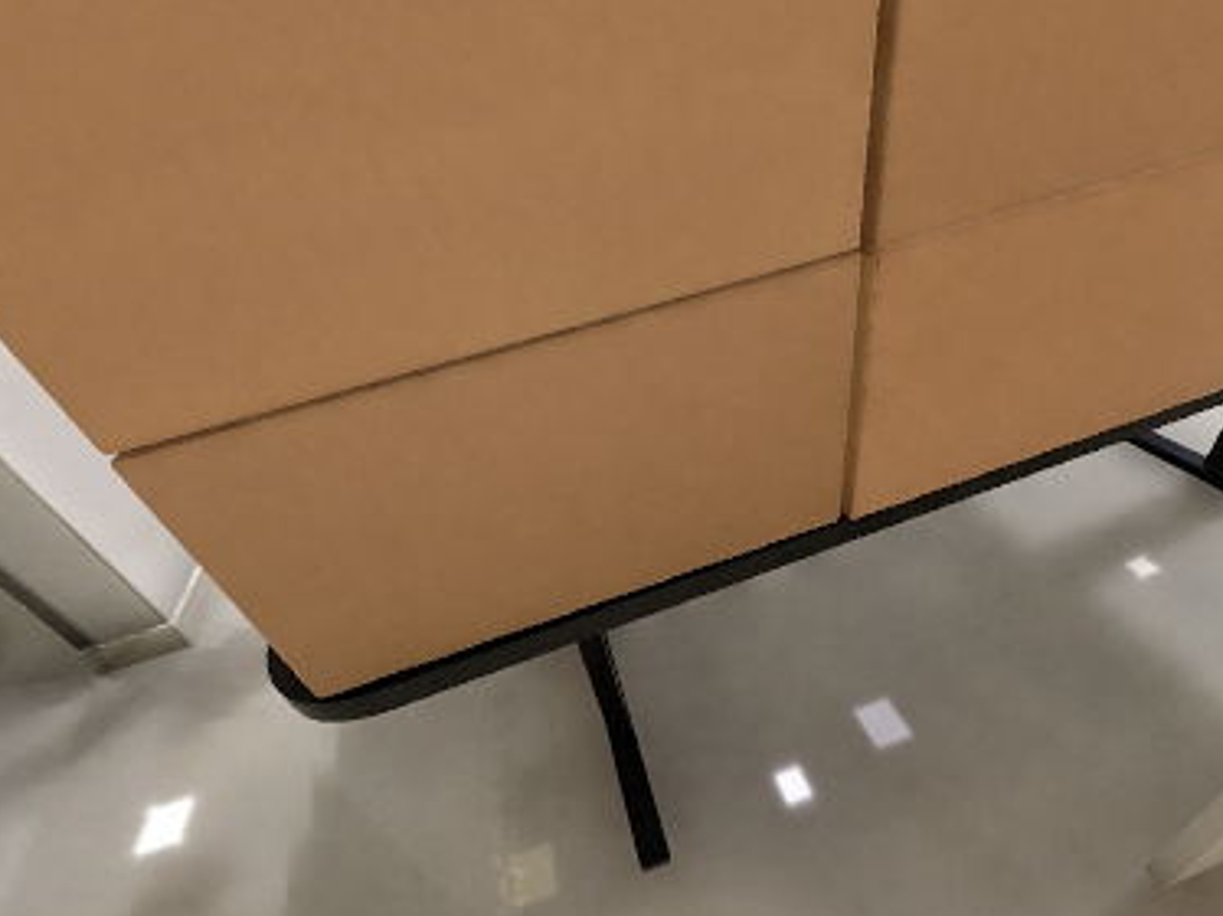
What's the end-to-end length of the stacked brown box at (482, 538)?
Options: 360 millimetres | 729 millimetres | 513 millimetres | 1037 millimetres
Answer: 360 millimetres
